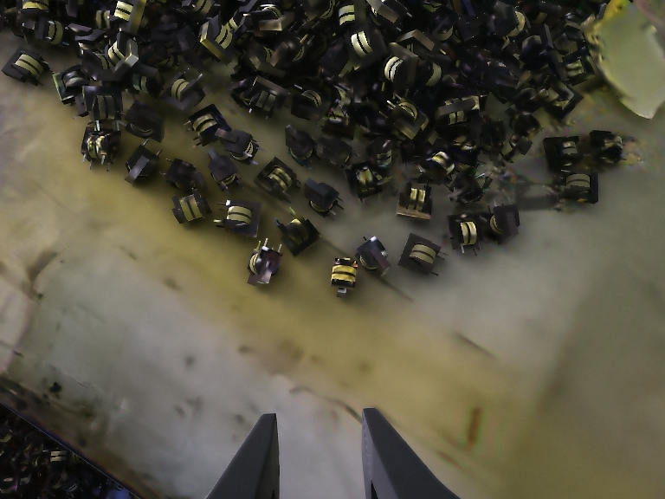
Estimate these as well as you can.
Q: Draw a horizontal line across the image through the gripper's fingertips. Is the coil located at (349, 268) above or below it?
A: In the image, the coil located at (349, 268) is above the gripper's fingertips.
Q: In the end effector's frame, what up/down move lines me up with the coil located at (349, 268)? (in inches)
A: Move the gripper 0.4 inches down.
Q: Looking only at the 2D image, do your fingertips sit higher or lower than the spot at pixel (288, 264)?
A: In the 2D image, the fingertips appear lower than the spot at pixel (288, 264).
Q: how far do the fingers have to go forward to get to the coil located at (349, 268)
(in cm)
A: Looks like 10.3 centimeters.
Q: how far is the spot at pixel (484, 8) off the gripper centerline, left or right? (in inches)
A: For the spot at pixel (484, 8): 3.2 inches right.
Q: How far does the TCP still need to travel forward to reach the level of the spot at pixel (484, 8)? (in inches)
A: Roughly 6.4 inches ahead of the tips.
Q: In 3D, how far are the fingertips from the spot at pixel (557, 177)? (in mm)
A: 187 millimeters.
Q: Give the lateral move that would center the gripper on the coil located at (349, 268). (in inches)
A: Looks like 0.6 inches right.
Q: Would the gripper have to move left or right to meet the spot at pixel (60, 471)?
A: Pretty sure it's left.
